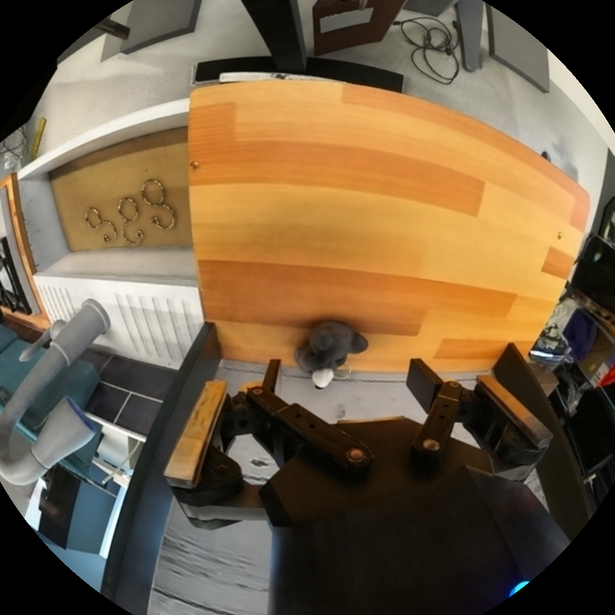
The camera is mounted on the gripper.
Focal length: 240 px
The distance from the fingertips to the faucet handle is 34.6 cm.
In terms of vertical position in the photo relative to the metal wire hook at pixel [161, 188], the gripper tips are further down.
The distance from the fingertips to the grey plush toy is 2.8 cm.
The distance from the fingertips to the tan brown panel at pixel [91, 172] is 39.0 cm.
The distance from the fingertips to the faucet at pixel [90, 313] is 27.9 cm.
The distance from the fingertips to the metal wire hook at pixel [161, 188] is 27.5 cm.
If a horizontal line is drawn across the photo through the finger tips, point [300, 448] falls below it.
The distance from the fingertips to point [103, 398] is 27.6 cm.
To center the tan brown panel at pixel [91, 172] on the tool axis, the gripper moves 31.7 cm left and 21.1 cm up.
